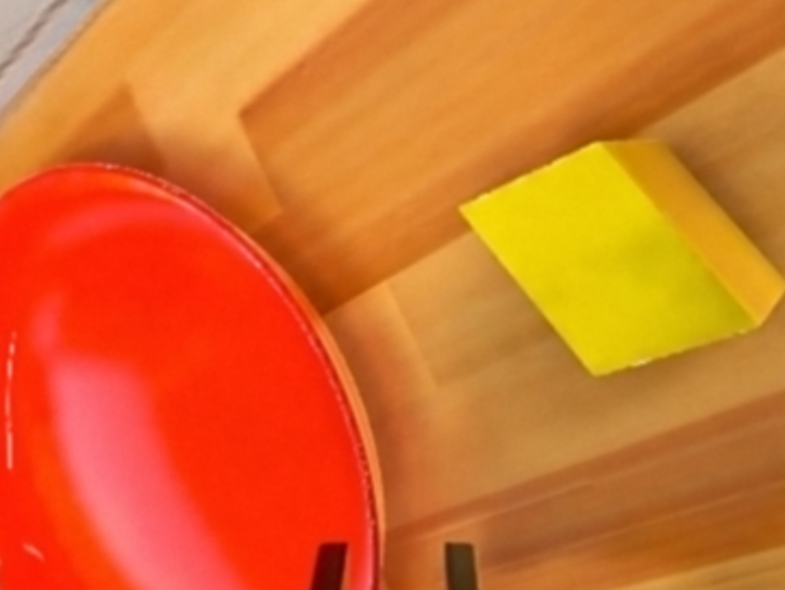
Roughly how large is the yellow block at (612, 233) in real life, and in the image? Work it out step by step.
Actual span ≈ 3.8 cm
Edge pixels: (554, 162), (702, 344)
Apparent span = √((702 - 554)² + (344 - 162)²) = 235 px
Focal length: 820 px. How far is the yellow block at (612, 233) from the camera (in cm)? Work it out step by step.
Depth = focal length · actual span / apparent span = 820 · 3.8 / 235 = 13.3 cm
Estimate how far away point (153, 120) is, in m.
0.237
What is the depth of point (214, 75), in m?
0.223
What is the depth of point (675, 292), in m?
0.132
